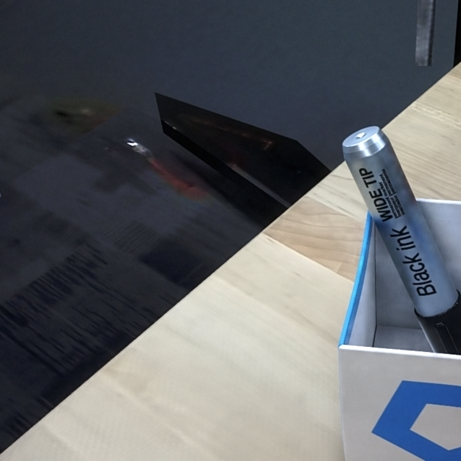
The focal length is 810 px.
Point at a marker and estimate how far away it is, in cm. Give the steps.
Pixel: (393, 222)
Edge pixels: (358, 131), (442, 312)
Span in the image = √((442 - 358)² + (312 - 131)²) = 200 px
True span ≈ 9.1 cm
Depth = focal length × true span / span in the image = 810 × 9.1 / 200 = 36.9 cm
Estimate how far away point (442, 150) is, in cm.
54.2
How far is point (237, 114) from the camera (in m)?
2.112
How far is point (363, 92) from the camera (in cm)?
215.2
